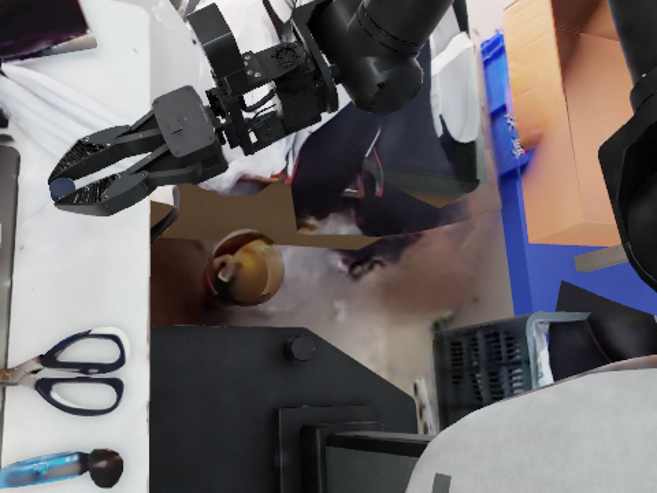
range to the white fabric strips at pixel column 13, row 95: 61.4 cm
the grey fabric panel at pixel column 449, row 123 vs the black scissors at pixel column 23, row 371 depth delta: 66.8 cm
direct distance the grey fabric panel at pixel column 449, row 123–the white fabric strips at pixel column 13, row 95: 86.8 cm
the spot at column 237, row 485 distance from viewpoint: 114.2 cm
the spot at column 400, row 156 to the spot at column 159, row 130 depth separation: 56.4 cm
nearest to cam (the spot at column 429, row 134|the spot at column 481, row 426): the spot at column 481, row 426
